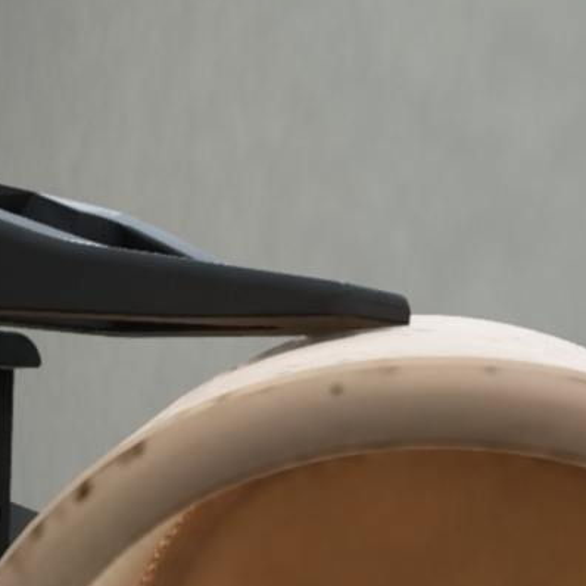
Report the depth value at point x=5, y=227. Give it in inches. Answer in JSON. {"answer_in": 4.9}
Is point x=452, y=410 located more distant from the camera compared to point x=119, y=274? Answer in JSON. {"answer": false}
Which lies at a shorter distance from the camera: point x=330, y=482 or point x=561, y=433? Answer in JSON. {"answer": "point x=561, y=433"}
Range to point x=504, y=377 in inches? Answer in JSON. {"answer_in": 3.0}
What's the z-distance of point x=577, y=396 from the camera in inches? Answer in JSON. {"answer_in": 2.9}
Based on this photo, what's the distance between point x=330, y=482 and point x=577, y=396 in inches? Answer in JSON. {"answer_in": 2.6}
